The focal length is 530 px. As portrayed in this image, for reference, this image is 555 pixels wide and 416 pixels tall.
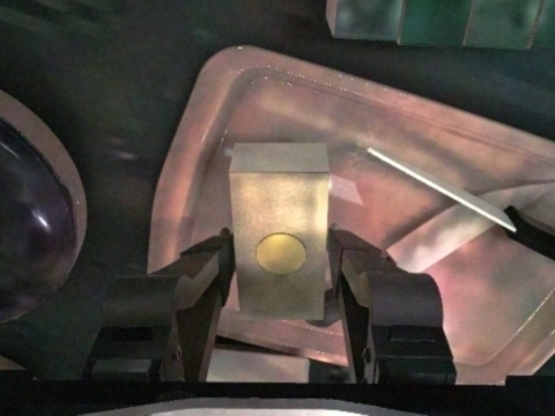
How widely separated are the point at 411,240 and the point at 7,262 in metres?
0.173

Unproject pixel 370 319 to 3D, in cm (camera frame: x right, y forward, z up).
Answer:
(2.5, 14.3, -3.1)

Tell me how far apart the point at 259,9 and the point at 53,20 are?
0.080 m

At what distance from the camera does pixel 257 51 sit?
200 mm

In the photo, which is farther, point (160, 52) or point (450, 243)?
point (450, 243)

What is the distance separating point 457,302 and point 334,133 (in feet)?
0.391

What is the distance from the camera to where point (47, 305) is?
0.929ft

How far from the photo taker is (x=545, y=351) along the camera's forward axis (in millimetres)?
280

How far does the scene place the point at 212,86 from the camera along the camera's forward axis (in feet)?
0.680

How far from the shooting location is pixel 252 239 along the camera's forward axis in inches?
7.71

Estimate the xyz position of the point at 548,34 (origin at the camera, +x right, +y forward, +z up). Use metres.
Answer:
(0.090, 0.172, 0.058)

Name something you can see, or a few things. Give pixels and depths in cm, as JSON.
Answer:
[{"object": "rectangular block", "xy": [271, 206], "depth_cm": 18.8}, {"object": "pan", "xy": [73, 190], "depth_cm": 20.9}]

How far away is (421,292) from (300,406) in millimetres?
54

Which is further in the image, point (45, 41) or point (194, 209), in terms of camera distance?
point (194, 209)

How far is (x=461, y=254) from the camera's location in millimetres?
261

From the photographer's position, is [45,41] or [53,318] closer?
[45,41]

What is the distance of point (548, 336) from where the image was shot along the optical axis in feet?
0.902

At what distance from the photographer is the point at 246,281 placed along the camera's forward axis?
207mm
